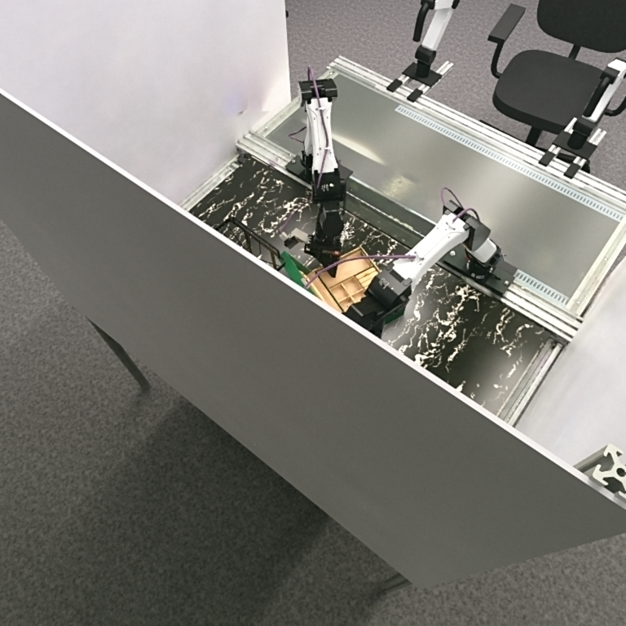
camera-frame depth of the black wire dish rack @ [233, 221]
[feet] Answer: 4.4
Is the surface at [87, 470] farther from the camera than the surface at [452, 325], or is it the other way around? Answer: surface at [87, 470]
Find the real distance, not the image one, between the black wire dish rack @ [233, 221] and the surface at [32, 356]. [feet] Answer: 4.7
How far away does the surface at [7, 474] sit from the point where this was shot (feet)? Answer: 6.7
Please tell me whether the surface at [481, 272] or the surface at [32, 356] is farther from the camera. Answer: surface at [32, 356]
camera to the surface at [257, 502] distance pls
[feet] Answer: 6.5
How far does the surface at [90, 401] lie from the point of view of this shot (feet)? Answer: 7.2
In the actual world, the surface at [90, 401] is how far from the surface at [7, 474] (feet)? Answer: 1.3
